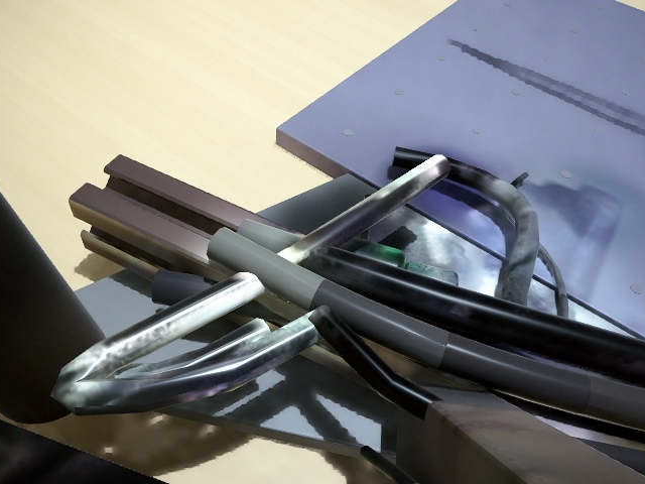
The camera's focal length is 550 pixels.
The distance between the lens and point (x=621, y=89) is 345 millimeters.
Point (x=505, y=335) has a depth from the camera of 177 millimeters.
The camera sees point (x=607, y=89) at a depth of 343 millimeters.
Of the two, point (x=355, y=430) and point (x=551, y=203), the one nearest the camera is point (x=355, y=430).
